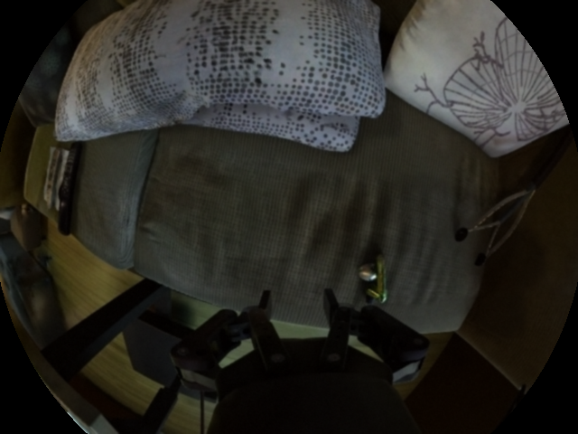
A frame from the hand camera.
**Question:** With the surface at <154, 297> as zero, what's the depth of the surface at <464, 350>? Answer in a sentence.
**Answer:** The gap is 130 millimetres.

**Question:** Checking: how far is the surface at <328, 31> from my camera right now? Tell me briefly.
**Answer:** Looks like 138 millimetres.

**Question:** I need the actual distance from the surface at <328, 31> to the surface at <464, 350>, not the on-screen one. Tell me briefly.
**Answer:** Just about 1579 millimetres.

**Question:** Could you work out the distance between the surface at <143, 92> and the surface at <236, 21>? Tell me briefly.
**Answer:** approx 132 millimetres

**Question:** What depth does the camera see the surface at <183, 359> at? Tell me briefly.
**Answer:** About 73 millimetres.

**Question:** which one closer to camera, the surface at <236, 21> or the surface at <97, 121>? Tell me briefly.
**Answer:** The surface at <236, 21>, it seems.

